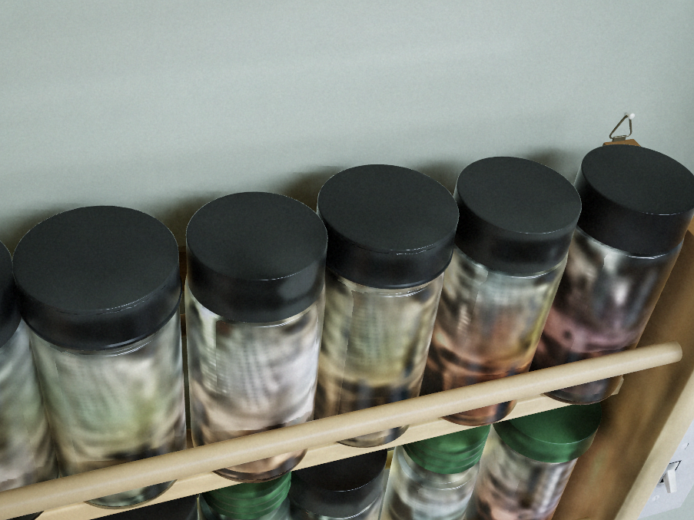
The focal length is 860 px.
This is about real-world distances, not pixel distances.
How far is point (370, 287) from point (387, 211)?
2.7 centimetres

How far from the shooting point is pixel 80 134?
294mm

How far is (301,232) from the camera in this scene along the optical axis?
0.919ft

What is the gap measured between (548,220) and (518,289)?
0.090ft

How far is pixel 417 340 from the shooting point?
31.4 centimetres

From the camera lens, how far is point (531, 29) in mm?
327

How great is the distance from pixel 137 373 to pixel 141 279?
3.3 centimetres

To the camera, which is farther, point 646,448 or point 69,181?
point 646,448

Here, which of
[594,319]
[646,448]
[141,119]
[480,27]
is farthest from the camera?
[646,448]

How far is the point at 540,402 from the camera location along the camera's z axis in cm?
37.9

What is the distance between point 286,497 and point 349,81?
0.607 feet

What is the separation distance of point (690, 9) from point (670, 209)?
0.307 feet

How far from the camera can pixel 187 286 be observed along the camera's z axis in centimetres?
28.5

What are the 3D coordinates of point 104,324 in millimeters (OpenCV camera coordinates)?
(-71, 19, 251)

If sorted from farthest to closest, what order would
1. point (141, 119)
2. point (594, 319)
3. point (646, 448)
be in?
point (646, 448), point (594, 319), point (141, 119)

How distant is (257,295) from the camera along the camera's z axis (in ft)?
0.87

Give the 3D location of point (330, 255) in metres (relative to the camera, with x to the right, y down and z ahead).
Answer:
(-0.005, -0.002, 0.291)

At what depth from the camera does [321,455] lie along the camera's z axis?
1.146ft

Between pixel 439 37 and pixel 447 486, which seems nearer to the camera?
pixel 439 37

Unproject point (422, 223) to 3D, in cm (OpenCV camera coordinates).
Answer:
(2.5, -1.2, 29.0)

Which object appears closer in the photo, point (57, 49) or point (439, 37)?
point (57, 49)

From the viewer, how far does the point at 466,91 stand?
33.6cm

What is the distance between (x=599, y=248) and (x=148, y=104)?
0.564 feet
